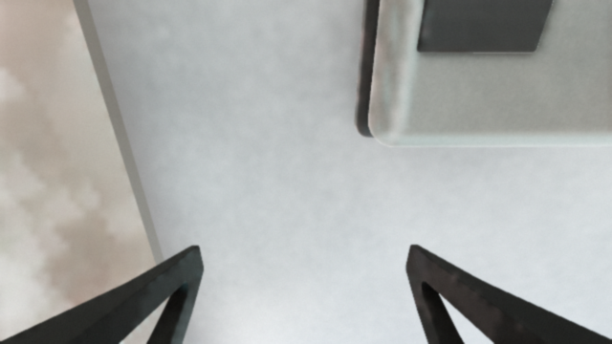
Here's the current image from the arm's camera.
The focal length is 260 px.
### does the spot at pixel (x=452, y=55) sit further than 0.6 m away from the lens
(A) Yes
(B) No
B

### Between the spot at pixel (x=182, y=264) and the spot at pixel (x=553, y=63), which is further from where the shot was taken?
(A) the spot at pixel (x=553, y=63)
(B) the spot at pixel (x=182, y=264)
A

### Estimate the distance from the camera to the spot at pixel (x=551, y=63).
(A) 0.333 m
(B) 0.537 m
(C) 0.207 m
A

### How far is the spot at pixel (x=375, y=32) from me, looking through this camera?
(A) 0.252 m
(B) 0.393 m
B

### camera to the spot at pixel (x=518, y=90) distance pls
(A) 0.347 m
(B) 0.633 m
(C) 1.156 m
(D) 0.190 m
A

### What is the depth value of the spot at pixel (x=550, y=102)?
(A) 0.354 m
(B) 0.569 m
A

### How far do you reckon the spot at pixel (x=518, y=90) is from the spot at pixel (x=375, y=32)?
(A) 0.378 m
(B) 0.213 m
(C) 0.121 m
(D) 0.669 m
B

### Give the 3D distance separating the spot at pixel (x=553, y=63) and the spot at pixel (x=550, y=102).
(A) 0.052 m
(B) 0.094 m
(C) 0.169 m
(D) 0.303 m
A

